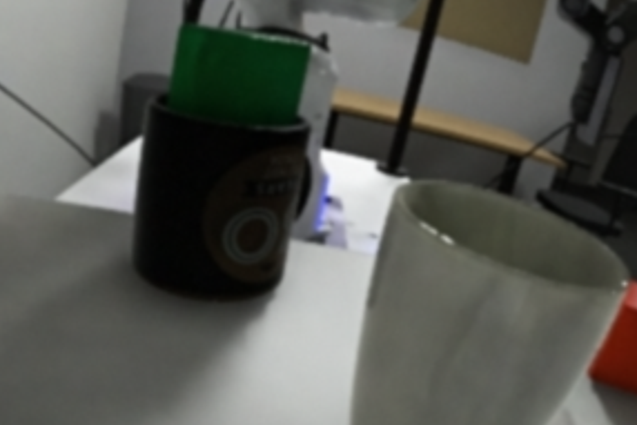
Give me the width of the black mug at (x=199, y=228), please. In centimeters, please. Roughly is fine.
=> 9 cm
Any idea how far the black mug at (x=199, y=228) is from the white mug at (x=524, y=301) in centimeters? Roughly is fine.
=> 17 cm
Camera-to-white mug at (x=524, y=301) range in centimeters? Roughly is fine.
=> 11 cm
